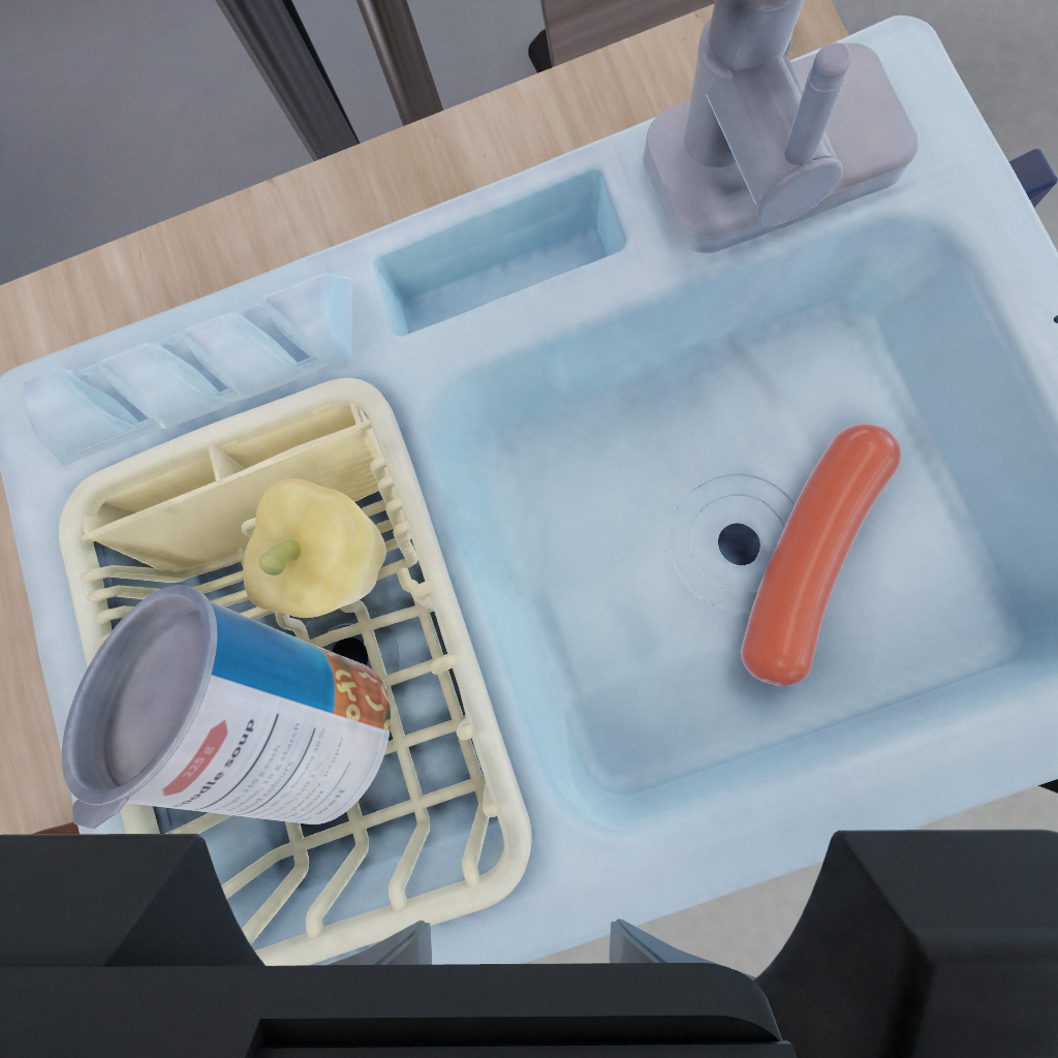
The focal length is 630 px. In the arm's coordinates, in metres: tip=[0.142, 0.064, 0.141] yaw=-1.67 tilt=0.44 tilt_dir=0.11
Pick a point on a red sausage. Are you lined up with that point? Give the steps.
Red sausage: pixel (838, 519)
Spot straight below the gripper: (541, 830)
Error right in the picture ~ 0.113 m
Error up in the picture ~ 0.108 m
Picture right, in the arm's axes = (cos(yaw), sin(yaw)) = (cos(-1.67), sin(-1.67)) = (-0.099, -0.995)
Picture up, in the arm's axes = (-sin(yaw), cos(yaw)) = (0.995, -0.099)
Move = error right * picture right + error up * picture up = 0.113 * (-0.099, -0.995) + 0.108 * (0.995, -0.099) = (0.096, -0.123) m
Target = tip + move = (0.142, 0.064) + (0.096, -0.123) = (0.238, -0.059) m
Length of the move = sqrt(0.096**2 + (-0.123)**2) = 0.156 m
Lined up (within 0.02 m)? 0.156 >= 0.02, so no
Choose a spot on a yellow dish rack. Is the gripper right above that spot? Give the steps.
Yellow dish rack: pixel (200, 499)
Spot straight below the gripper: (541, 830)
Error right in the picture ~ -0.125 m
Error up in the picture ~ 0.113 m
Picture right, in the arm's axes = (cos(yaw), sin(yaw)) = (cos(-1.67), sin(-1.67)) = (-0.099, -0.995)
Picture up, in the arm's axes = (-sin(yaw), cos(yaw)) = (0.995, -0.099)
Move = error right * picture right + error up * picture up = -0.125 * (-0.099, -0.995) + 0.113 * (0.995, -0.099) = (0.125, 0.113) m
Target = tip + move = (0.142, 0.064) + (0.125, 0.113) = (0.267, 0.177) m
Length of the move = sqrt(0.125**2 + 0.113**2) = 0.169 m
Lined up (within 0.02 m)? 0.169 >= 0.02, so no
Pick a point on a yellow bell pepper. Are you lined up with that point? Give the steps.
Yellow bell pepper: pixel (321, 541)
Spot straight below the gripper: (541, 830)
Error right in the picture ~ -0.070 m
Error up in the picture ~ 0.095 m
Picture right, in the arm's axes = (cos(yaw), sin(yaw)) = (cos(-1.67), sin(-1.67)) = (-0.099, -0.995)
Picture up, in the arm's axes = (-sin(yaw), cos(yaw)) = (0.995, -0.099)
Move = error right * picture right + error up * picture up = -0.070 * (-0.099, -0.995) + 0.095 * (0.995, -0.099) = (0.101, 0.060) m
Target = tip + move = (0.142, 0.064) + (0.101, 0.060) = (0.243, 0.124) m
Length of the move = sqrt(0.101**2 + 0.060**2) = 0.117 m
Lined up (within 0.02 m)? 0.117 >= 0.02, so no
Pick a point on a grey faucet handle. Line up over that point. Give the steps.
Grey faucet handle: pixel (827, 67)
Spot straight below the gripper: (541, 830)
Error right in the picture ~ 0.072 m
Error up in the picture ~ 0.197 m
Picture right, in the arm's axes = (cos(yaw), sin(yaw)) = (cos(-1.67), sin(-1.67)) = (-0.099, -0.995)
Picture up, in the arm's axes = (-sin(yaw), cos(yaw)) = (0.995, -0.099)
Move = error right * picture right + error up * picture up = 0.072 * (-0.099, -0.995) + 0.197 * (0.995, -0.099) = (0.189, -0.091) m
Target = tip + move = (0.142, 0.064) + (0.189, -0.091) = (0.331, -0.027) m
Length of the move = sqrt(0.189**2 + (-0.091)**2) = 0.210 m
Lined up already (within 0.02 m)? 0.210 >= 0.02, so no
